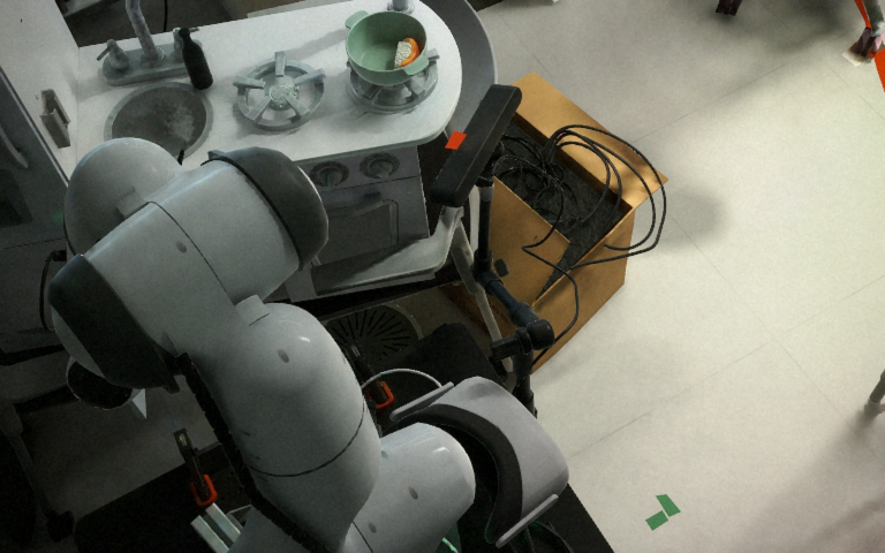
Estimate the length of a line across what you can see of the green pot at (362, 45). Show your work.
Actual size: about 11.9 cm
Edge pixels: (345, 49), (427, 45)
Apparent size = sqrt((427 - 345)^2 + (49 - 45)^2) = 82 px
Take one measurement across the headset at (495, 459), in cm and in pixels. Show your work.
Actual size: about 20.4 cm
Edge pixels: (438, 389), (540, 515)
Apparent size = sqrt((540 - 438)^2 + (515 - 389)^2) = 162 px
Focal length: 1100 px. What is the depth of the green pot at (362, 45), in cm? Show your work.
Distance from the camera = focal length * actual size / apparent size = 1100 * 11.9 / 82 = 159.6 cm
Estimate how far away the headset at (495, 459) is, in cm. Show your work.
Distance from the camera = focal length * actual size / apparent size = 1100 * 20.4 / 162 = 138.5 cm
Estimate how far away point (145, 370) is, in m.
0.775
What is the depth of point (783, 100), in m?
2.712
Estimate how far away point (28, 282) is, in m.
1.722
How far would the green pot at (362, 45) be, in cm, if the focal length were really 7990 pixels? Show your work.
Distance from the camera = focal length * actual size / apparent size = 7990 * 11.9 / 82 = 1159.5 cm
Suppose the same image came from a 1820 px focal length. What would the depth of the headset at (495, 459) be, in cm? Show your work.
Distance from the camera = focal length * actual size / apparent size = 1820 * 20.4 / 162 = 229.2 cm
